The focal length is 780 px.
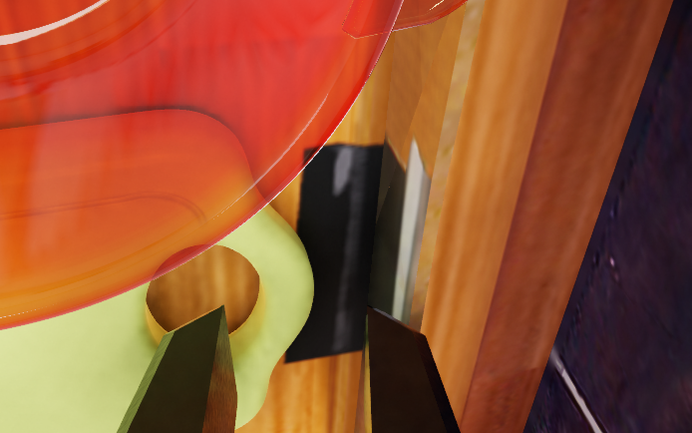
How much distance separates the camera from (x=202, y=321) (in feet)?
0.39

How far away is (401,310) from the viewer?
0.457ft

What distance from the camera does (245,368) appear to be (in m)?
0.15

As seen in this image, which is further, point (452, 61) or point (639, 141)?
point (639, 141)

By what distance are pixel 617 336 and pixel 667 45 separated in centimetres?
6.1

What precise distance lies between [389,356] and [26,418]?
0.239 feet

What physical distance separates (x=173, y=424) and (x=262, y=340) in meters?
0.04

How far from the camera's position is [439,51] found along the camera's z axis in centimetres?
10.6

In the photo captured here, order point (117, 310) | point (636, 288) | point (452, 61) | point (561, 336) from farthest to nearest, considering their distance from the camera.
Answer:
1. point (561, 336)
2. point (636, 288)
3. point (117, 310)
4. point (452, 61)

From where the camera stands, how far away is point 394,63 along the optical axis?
0.12m

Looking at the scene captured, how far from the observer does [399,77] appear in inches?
4.87

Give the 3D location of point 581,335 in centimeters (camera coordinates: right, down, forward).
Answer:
(5.3, 2.7, 17.7)

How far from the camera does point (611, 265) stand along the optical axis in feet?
0.53

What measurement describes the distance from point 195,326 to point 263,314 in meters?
0.03

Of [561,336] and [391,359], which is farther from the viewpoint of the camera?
[561,336]

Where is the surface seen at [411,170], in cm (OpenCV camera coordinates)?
(1.0, -0.7, 12.4)

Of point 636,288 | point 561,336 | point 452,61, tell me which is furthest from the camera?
point 561,336

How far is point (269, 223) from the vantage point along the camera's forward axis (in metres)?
0.13

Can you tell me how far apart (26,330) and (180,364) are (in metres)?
0.03

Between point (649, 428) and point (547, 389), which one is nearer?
point (649, 428)

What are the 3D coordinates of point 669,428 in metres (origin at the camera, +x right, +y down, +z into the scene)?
(0.061, 0.040, 0.149)

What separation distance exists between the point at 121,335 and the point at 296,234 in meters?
0.04

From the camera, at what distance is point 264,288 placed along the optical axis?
0.14 meters
